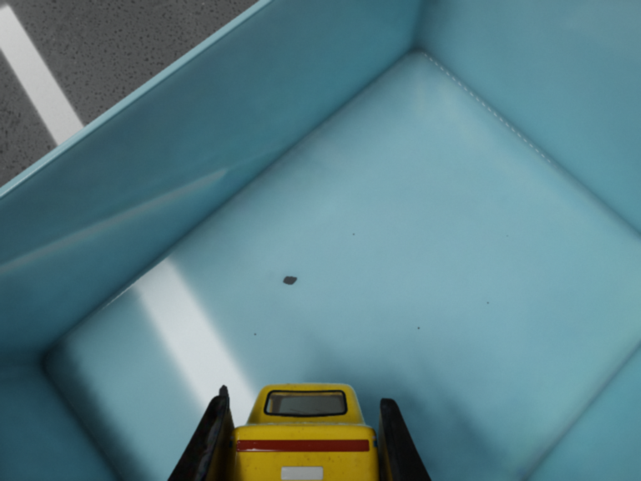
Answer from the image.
Q: Could you check if the point at (325, 205) is closer to the camera than 11 cm?
A: No.
Q: Which sits further from the lens, the point at (319, 272) or the point at (104, 200)?
A: point at (319, 272)
Q: What's the spatial distance between the point at (456, 443) and the point at (161, 43)? Report lengths in centimeters. Leave out the unit.
A: 30.6
Q: So how far is the point at (319, 272) from the point at (191, 56)? Report lengths in centimeters. Leave out the unit.
A: 12.4
